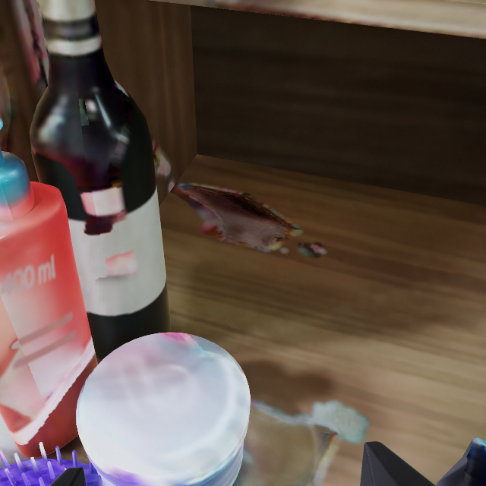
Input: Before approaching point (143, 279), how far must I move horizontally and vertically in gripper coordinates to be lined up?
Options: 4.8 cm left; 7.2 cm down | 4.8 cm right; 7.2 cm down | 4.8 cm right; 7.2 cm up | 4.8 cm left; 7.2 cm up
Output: 4.8 cm left; 7.2 cm down
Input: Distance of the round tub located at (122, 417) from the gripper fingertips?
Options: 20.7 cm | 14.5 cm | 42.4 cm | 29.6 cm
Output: 20.7 cm
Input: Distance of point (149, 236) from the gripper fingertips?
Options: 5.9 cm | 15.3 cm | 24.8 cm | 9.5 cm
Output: 24.8 cm
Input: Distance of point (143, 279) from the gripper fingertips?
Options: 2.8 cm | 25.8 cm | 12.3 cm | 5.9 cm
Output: 25.8 cm
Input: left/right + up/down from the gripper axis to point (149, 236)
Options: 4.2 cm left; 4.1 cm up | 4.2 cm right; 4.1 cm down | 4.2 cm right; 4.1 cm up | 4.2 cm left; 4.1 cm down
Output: 4.2 cm left; 4.1 cm down
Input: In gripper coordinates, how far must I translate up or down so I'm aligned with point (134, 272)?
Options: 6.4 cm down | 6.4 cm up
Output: 6.4 cm down
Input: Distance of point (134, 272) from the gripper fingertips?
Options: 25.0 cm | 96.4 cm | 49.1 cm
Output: 25.0 cm
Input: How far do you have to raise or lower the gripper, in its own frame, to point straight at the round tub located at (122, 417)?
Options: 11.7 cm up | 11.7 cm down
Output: 11.7 cm down
